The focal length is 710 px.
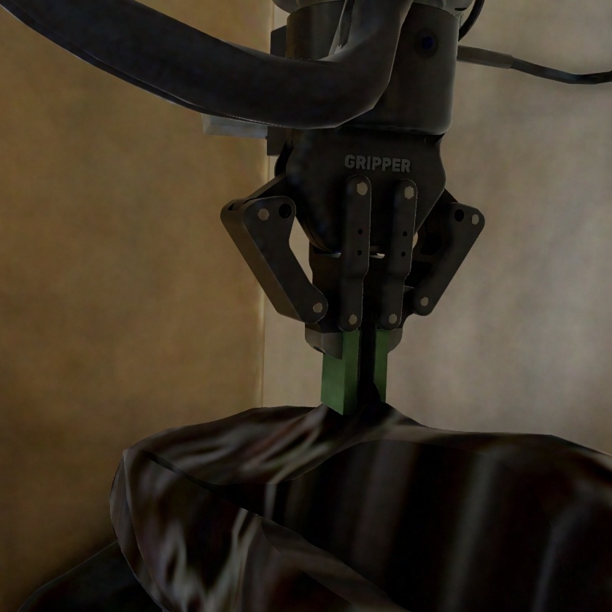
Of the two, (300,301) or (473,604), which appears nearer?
(473,604)

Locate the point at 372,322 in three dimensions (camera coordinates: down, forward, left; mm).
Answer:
(7, 323, -30)

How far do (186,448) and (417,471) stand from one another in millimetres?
140

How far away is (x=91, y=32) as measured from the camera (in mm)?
185

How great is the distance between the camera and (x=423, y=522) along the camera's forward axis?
25.6cm

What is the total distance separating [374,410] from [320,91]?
0.506 ft

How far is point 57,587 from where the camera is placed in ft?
1.309

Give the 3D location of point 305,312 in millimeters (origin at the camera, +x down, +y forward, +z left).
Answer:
(3, 300, 0)

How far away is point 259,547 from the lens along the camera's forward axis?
0.796ft

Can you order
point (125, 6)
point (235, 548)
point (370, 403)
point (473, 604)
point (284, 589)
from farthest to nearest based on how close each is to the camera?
point (370, 403) → point (235, 548) → point (473, 604) → point (284, 589) → point (125, 6)

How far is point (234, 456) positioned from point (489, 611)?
15.6 cm

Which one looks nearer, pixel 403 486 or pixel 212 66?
pixel 212 66

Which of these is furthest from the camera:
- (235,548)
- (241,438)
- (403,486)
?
(241,438)

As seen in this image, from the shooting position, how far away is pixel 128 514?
36.8 centimetres

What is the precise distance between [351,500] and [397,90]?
162 mm

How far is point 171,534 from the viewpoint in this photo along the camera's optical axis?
32.7 centimetres

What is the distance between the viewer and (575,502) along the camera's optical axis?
23.6cm

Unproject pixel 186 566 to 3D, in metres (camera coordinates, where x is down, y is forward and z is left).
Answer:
(0.118, 0.317, 0.054)

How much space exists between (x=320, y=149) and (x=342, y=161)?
1.2cm

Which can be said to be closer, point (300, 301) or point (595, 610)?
point (595, 610)

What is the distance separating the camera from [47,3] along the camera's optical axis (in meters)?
0.184

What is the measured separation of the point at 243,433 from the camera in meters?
0.386
